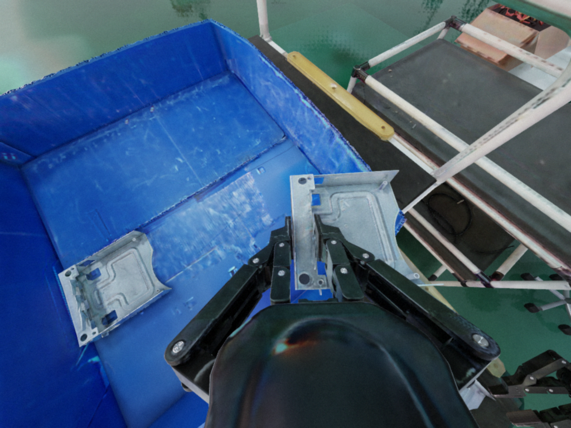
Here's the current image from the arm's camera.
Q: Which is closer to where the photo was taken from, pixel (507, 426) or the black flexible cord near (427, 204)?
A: Pixel (507, 426)
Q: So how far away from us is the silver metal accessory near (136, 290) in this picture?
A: 26.5 centimeters
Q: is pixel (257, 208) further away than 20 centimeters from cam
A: Yes
